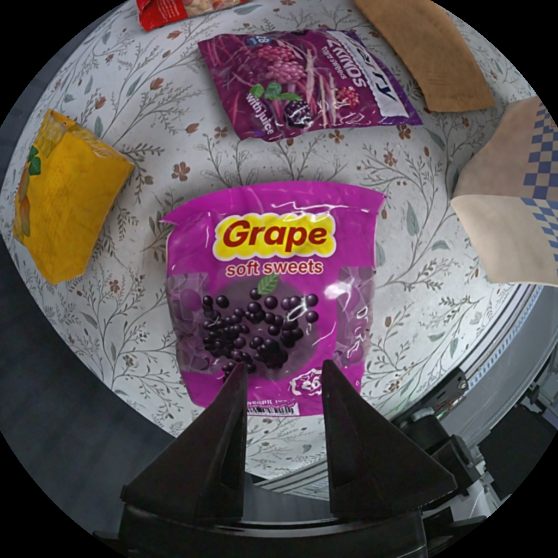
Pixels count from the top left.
Do you need to move left to be aligned with the yellow mango snack bag at (68, 217)? (yes/no)

yes

to point at point (143, 225) how must the gripper move in left right and up down
(Unit: inches) Tell me briefly.

Just 4.8 inches to the left and 2.0 inches up.

camera view, up or down, to get the fingers pointed at the yellow mango snack bag at (68, 217)
Tell me briefly.

In the picture, up.

Euclidean distance, fingertips → point (271, 51) (inches)? Tell me briefly.

8.4 inches from the fingertips.

Which is closest to the pincers, the purple snack bag at (286, 93) or point (484, 213)? Answer in a sentence.

Closer one's the purple snack bag at (286, 93).

distance camera the yellow mango snack bag at (68, 217)
(Unit: inches) Tell me briefly.

Somewhere near 4.1 inches.

